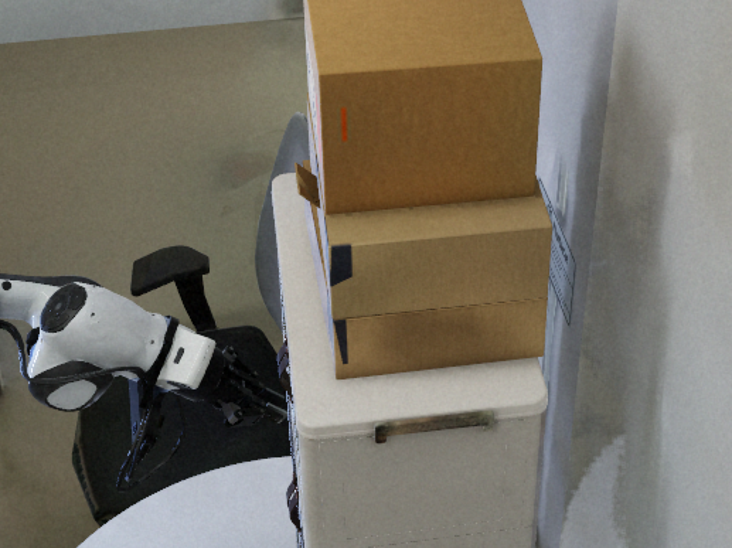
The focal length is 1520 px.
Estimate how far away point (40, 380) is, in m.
1.84
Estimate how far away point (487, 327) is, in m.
1.78
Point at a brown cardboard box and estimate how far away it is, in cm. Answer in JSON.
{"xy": [473, 242], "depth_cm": 169.2}
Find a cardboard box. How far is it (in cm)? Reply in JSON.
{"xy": [443, 88], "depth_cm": 162.3}
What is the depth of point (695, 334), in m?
1.73
